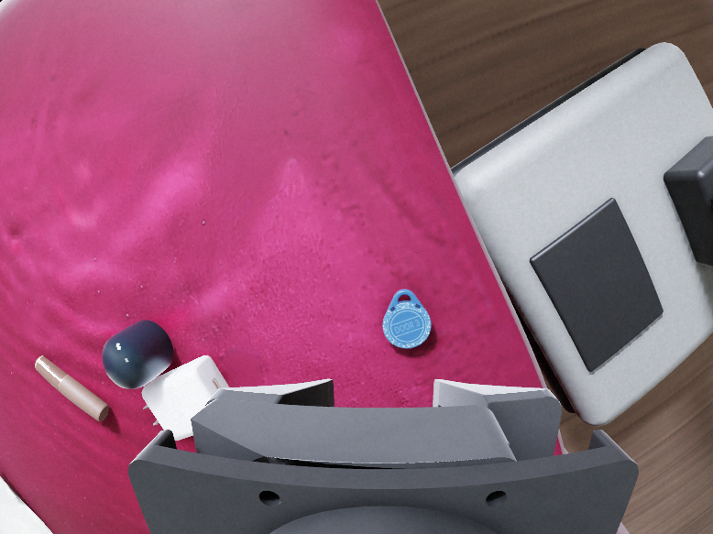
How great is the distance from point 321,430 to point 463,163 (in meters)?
0.52

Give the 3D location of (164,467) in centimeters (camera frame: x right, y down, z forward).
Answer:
(-3.7, 3.8, 6.3)

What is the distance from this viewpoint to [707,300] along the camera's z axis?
1.472 ft

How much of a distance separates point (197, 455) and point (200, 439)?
0.01 metres

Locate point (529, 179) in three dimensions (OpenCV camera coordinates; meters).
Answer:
(0.212, -0.107, 0.444)

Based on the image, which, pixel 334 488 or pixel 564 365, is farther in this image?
pixel 564 365

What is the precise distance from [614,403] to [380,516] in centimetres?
60.3

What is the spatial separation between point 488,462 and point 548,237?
0.45 metres

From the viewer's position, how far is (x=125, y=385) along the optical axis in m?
0.20

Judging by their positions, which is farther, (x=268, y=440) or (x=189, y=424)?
(x=189, y=424)

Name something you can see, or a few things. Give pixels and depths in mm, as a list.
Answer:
- dark blue domed capsule [135, 364]: 198 mm
- blue key fob tag [402, 321]: 216 mm
- brown cylinder tube [60, 379]: 236 mm

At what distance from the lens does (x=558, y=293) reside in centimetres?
45.9

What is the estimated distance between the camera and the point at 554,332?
0.48 m

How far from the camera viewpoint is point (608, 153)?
1.404 feet

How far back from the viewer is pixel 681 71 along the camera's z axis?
39.2 cm

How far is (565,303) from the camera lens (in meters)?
0.46

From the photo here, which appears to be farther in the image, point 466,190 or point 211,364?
point 466,190

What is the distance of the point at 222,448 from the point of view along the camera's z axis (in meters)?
0.08
